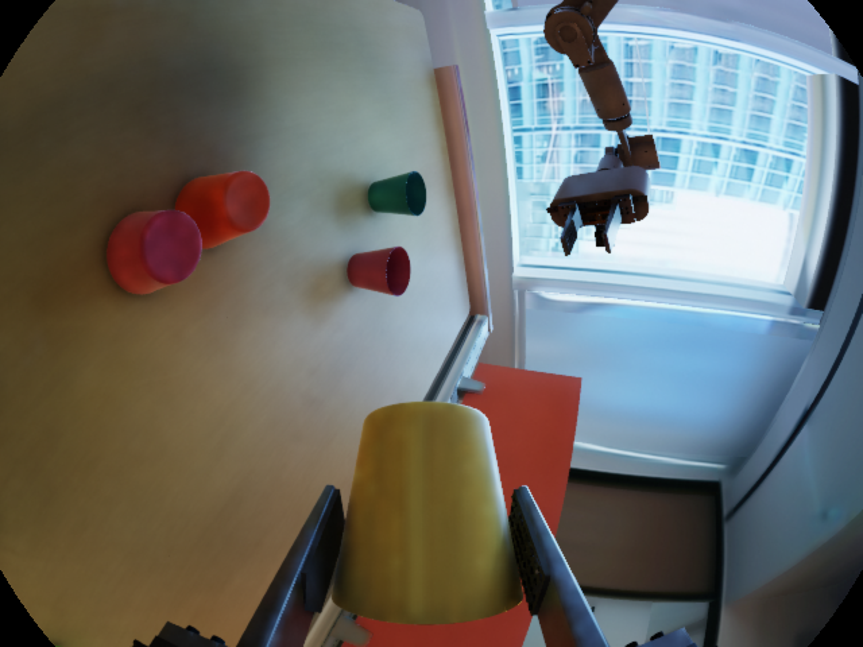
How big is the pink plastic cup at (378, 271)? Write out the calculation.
True span ≈ 10.3 cm
Opposite edges: (346, 271), (411, 271)
Apparent span = 411 - 346 = 65 px
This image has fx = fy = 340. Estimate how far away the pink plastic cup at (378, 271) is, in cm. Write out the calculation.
Distance = focal length × true span / apparent span = 340 × 10.3 / 65 = 53.9 cm
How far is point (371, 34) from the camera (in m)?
0.461
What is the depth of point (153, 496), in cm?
23.6
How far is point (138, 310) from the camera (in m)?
0.231
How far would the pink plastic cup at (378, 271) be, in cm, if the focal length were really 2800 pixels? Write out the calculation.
Distance = focal length × true span / apparent span = 2800 × 10.3 / 65 = 443.7 cm
